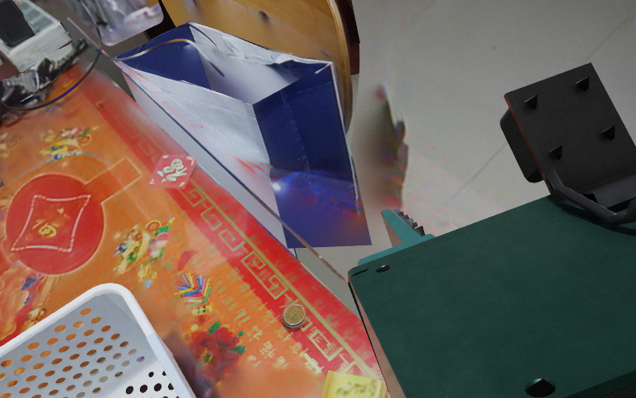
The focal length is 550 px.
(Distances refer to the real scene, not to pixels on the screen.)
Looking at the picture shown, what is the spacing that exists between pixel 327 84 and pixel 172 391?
0.449 meters

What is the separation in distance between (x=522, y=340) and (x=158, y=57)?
0.895 m

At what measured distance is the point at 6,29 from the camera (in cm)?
83.2

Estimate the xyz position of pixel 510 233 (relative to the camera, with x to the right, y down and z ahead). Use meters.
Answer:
(0.052, 0.009, 0.147)

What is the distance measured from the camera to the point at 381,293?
138 mm

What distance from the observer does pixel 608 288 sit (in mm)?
103

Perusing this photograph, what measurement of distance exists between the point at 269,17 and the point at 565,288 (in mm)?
821

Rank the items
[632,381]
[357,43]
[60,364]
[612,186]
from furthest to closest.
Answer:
[357,43], [60,364], [612,186], [632,381]

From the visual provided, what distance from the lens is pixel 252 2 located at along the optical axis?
884 mm

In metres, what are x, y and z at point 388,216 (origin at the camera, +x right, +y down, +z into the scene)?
(0.031, 0.008, 0.241)

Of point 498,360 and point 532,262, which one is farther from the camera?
point 532,262

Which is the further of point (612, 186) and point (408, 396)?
point (612, 186)

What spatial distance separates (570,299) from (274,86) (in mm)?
786

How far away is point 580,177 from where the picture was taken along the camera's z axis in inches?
6.02

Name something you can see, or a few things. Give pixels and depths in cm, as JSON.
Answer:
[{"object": "white perforated plastic basket", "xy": [132, 330], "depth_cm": 48.0}, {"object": "small round disc", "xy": [299, 314], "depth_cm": 52.5}]

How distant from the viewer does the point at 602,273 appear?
10.9cm

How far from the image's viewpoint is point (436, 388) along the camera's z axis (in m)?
0.092

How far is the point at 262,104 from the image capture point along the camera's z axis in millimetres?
688
